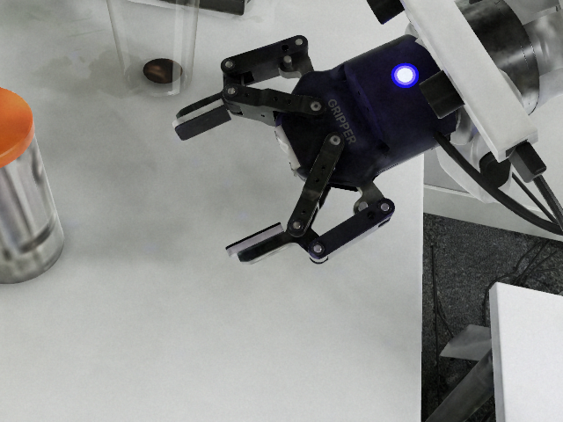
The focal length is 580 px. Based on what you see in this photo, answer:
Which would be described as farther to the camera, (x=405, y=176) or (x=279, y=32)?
(x=279, y=32)

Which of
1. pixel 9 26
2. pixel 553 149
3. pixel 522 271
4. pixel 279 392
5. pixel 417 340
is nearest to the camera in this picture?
pixel 279 392

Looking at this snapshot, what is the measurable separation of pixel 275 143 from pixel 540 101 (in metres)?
0.28

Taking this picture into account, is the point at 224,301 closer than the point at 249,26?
Yes

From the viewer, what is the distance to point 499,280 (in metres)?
1.62

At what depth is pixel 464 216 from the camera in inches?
68.51

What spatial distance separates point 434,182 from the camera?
5.498 ft

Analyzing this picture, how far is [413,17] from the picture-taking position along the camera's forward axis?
286 millimetres

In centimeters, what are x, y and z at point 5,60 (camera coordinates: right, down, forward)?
(-29.1, -15.9, 60.9)

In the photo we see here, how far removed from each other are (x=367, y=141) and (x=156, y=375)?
0.730 feet

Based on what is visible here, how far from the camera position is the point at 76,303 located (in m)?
0.44

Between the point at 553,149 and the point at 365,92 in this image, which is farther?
the point at 553,149

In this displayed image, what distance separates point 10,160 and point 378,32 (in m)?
0.51

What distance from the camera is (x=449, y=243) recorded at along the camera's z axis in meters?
1.69

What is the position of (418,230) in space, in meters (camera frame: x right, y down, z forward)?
(0.125, 0.018, 0.529)

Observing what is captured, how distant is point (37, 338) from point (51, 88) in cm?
28.2

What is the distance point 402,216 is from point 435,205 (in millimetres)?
1236

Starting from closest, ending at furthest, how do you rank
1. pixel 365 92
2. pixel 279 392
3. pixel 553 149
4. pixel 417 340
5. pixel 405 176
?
pixel 365 92, pixel 279 392, pixel 417 340, pixel 405 176, pixel 553 149

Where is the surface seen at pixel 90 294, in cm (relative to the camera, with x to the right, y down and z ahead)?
(-14.8, 6.5, 44.8)

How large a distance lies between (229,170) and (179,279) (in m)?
0.13

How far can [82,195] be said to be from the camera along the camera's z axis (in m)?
0.51

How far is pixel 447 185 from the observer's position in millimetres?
1678

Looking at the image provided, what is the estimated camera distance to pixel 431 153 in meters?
1.59
